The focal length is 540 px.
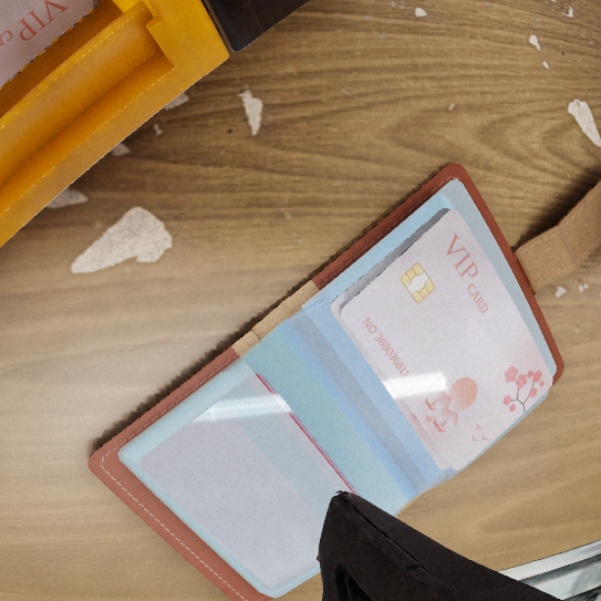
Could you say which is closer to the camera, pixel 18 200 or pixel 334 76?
pixel 18 200

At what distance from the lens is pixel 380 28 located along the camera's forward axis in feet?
0.558

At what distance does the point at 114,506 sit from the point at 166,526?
0.073 feet

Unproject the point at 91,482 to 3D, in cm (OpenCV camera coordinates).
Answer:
(-7.7, 6.9, 18.6)

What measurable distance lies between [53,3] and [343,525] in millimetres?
157

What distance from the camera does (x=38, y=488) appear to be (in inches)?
7.15

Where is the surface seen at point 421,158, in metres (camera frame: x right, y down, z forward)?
(0.044, -0.049, 0.184)

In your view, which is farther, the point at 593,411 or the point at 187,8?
the point at 593,411

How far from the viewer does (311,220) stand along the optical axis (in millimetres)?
180

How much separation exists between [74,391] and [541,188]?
0.191 metres

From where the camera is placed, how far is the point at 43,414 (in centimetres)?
17.5

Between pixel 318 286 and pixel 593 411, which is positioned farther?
pixel 593 411

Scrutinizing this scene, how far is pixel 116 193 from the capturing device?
0.537 ft

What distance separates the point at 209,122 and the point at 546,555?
0.262 m

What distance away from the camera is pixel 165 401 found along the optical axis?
7.01 inches

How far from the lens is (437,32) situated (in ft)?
0.573

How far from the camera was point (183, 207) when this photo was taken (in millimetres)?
170

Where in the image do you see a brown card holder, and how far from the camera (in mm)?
(214,459), 180 mm
